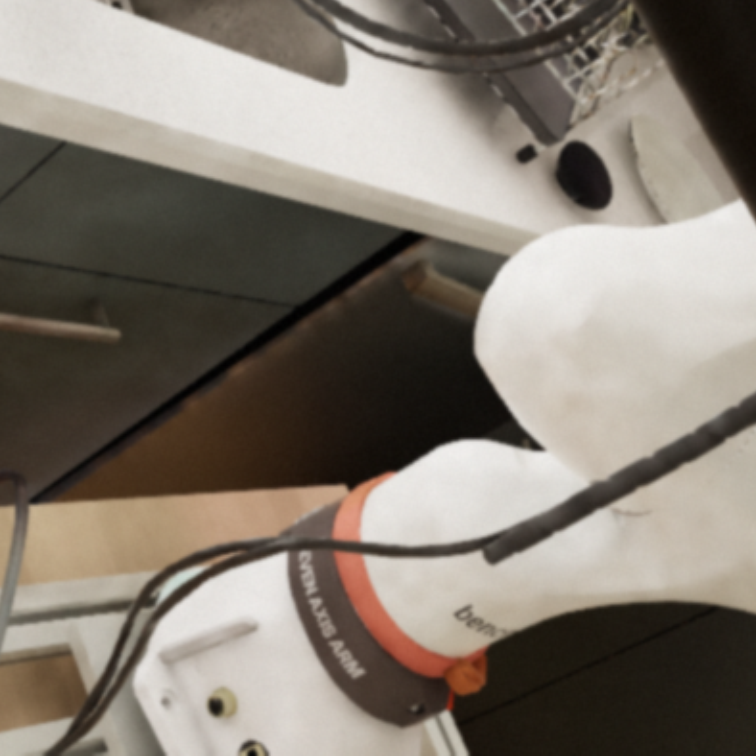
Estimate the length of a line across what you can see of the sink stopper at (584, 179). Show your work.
Real span ≈ 7.4 cm
Opposite edges: (567, 144), (600, 210)
Apparent span = sqrt((600 - 567)^2 + (210 - 144)^2) = 74 px
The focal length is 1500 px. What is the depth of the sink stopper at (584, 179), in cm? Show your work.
Distance = focal length * real span / apparent span = 1500 * 7.4 / 74 = 150.0 cm
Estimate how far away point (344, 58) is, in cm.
132.3
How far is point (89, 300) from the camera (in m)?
1.25
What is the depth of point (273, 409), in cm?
160.9
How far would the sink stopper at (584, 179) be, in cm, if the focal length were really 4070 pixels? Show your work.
Distance = focal length * real span / apparent span = 4070 * 7.4 / 74 = 407.0 cm
